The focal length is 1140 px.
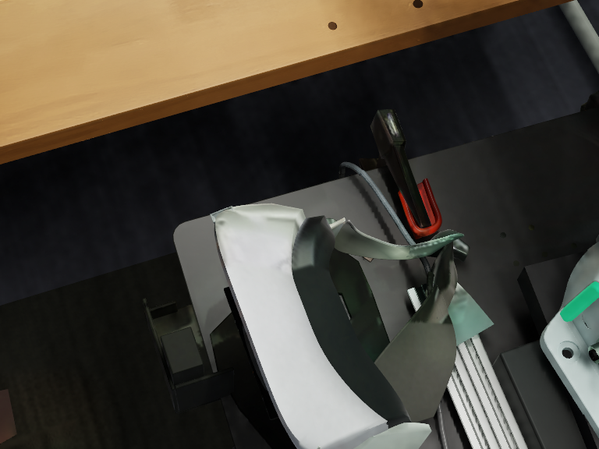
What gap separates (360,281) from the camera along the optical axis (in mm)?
910

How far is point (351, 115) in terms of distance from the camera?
6.434ft

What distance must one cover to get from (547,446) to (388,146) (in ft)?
0.88

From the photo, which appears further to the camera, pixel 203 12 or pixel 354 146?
pixel 354 146

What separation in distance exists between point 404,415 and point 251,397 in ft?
0.55

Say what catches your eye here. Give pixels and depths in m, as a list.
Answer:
- headset (278, 303): 0.699 m

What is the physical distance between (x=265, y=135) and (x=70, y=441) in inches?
23.75

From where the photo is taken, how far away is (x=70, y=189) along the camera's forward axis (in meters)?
1.88

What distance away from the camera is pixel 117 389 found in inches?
68.29

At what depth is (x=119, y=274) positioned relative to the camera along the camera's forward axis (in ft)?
5.95

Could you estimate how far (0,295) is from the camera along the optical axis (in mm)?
1791

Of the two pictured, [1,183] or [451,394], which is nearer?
[451,394]

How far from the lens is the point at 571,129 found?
3.235 feet

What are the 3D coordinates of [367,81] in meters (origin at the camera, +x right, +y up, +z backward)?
(0.119, 0.250, -1.993)

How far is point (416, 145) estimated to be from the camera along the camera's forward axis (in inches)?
76.46

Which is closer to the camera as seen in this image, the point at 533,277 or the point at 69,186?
the point at 533,277

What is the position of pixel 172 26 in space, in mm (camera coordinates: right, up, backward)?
(-110, 173, -991)

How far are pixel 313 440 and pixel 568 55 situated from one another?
1.50 meters
